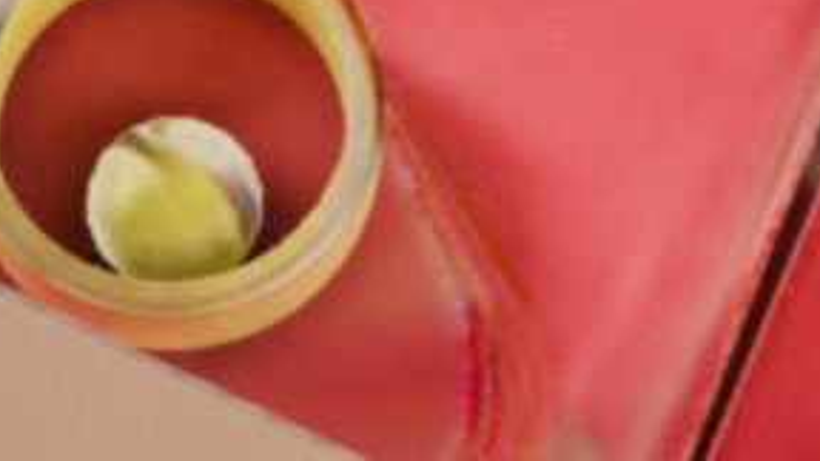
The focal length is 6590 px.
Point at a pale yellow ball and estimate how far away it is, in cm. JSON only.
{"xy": [166, 194], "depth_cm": 139.3}
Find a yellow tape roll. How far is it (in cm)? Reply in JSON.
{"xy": [288, 280], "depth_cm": 137.6}
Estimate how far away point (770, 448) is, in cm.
142.3
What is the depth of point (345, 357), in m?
1.419
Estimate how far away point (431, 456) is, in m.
1.415
